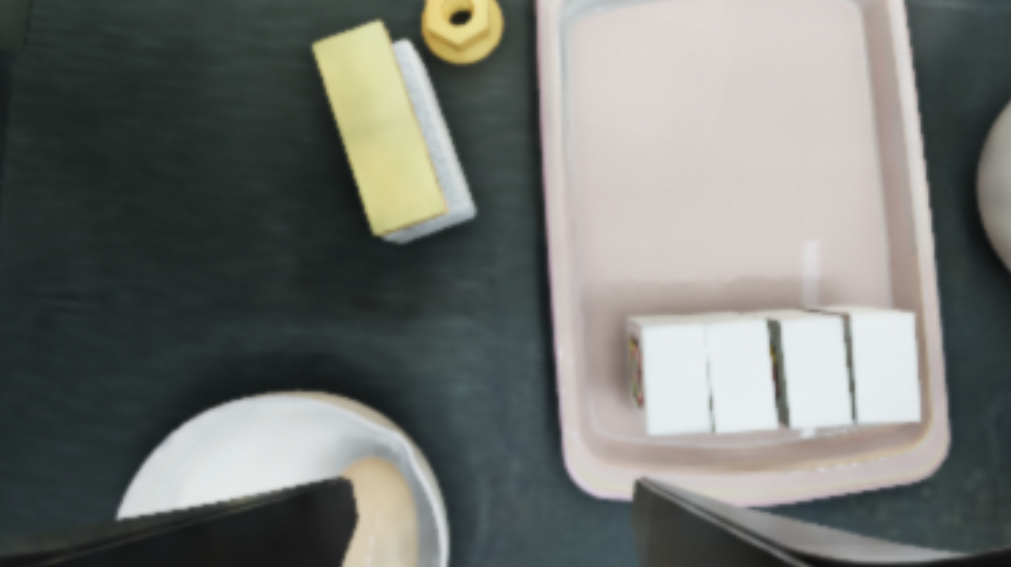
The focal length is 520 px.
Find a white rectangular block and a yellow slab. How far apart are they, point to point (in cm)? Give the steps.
White rectangular block: at (669, 387), depth ≈ 17.5 cm
Yellow slab: at (373, 75), depth ≈ 18.9 cm
Offset across the image ≈ 15.2 cm
Depth offset = 18.9 − 17.5 = 1.4 cm
Distance = √(offset across the image² + depth offset²) = √(15.2² + 1.4²) = 15.3 cm
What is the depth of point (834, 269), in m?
0.212
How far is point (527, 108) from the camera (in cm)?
22.1
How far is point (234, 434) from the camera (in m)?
0.204
